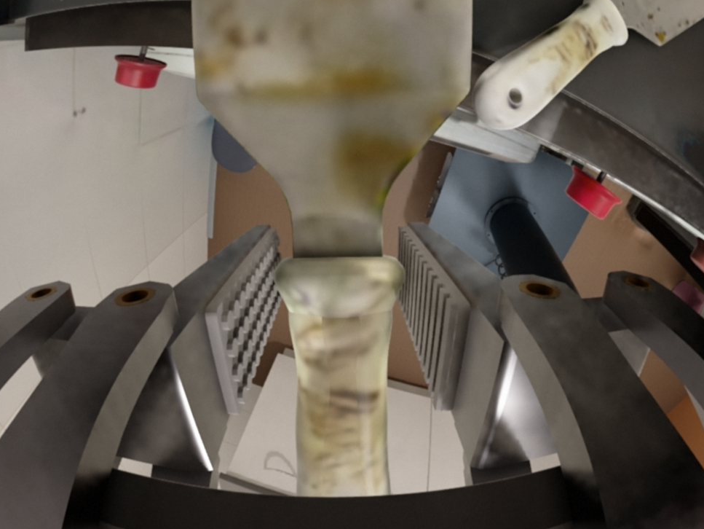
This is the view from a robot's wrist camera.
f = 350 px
(1) Which is more close to camera, the white handled spatula at <519, 76> or the surface at <270, 128>?
Solution: the surface at <270, 128>
(2) Estimate, in the real 3D scene, the distance from the white handled spatula at <519, 76> to the surface at <278, 377>. Answer in meters.
Solution: Best guess: 1.781 m.
(3) What's the range from the camera to the surface at <97, 378>, in meters?
Solution: Roughly 0.024 m from the viewpoint.
(4) Give me the direct distance from the surface at <97, 378> to the surface at <517, 151>. Answer in meters.
Solution: It comes to 0.488 m.
(5) How much farther into the scene does the surface at <278, 377> lie than the surface at <517, 151>, in meters?
Solution: 1.303 m, approximately.
(6) Quick sanity check: the surface at <346, 206> more than 0.05 m out from the camera?
Solution: Yes.
